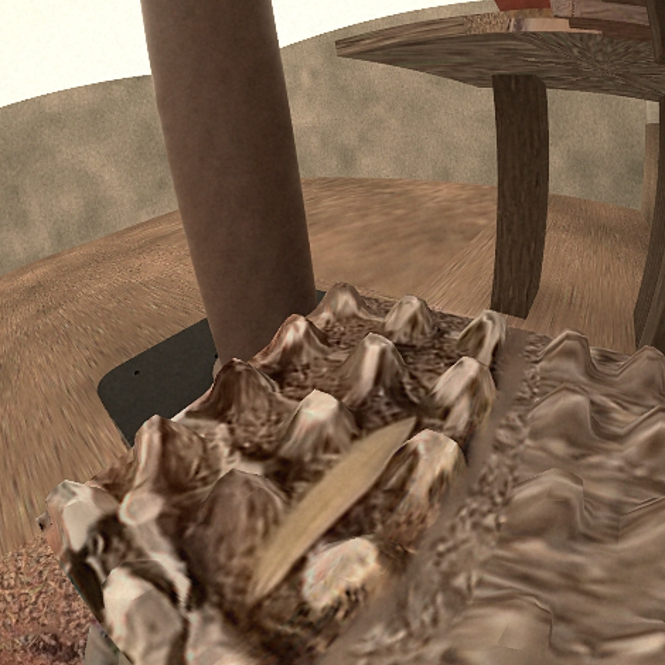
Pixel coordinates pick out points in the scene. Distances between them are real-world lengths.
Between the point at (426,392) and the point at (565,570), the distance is 9.7 cm.
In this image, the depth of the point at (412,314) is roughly 19.7 cm.
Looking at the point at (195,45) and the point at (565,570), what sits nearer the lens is the point at (565,570).
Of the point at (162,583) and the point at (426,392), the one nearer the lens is the point at (162,583).
